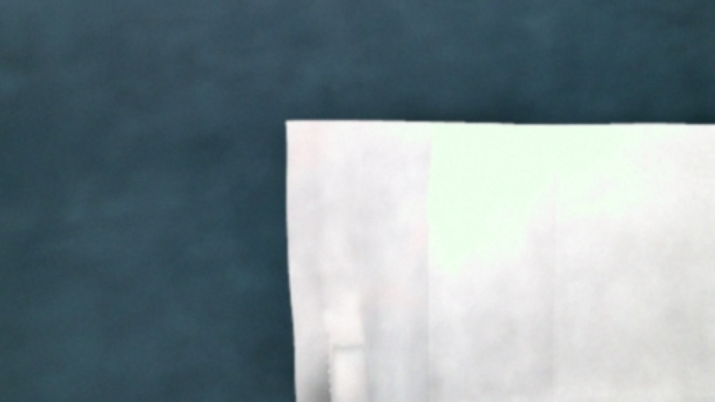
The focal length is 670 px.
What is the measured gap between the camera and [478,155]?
7.52 inches

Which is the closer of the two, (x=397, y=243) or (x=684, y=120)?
(x=397, y=243)

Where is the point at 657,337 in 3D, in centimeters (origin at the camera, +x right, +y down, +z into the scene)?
(9.9, 4.5, 22.1)

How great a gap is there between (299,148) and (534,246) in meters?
0.095

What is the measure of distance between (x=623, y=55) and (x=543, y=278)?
7.5 centimetres

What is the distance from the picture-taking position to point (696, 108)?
0.218 meters

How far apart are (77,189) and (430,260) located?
0.323 ft

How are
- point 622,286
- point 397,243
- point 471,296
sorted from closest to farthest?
point 397,243 → point 471,296 → point 622,286

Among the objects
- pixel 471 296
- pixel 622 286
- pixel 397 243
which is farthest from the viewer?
pixel 622 286

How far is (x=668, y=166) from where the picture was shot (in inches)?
8.48

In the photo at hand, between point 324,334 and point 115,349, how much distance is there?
0.074 m

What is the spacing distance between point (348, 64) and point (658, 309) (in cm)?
12.9

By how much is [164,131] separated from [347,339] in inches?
3.13

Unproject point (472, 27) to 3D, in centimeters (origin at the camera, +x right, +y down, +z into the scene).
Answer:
(3.4, -5.2, 19.9)

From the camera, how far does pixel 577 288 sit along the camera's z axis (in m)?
0.212

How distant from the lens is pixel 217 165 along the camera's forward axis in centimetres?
18.7

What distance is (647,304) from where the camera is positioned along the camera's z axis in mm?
219

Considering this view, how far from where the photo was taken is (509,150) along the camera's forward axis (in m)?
0.197

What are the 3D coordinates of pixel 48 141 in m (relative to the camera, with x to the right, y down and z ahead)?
(-0.082, -0.016, 0.178)

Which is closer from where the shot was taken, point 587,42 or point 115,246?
point 115,246

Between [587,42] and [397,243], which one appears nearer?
[397,243]

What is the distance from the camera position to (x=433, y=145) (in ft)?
0.600

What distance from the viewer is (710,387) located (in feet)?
0.746
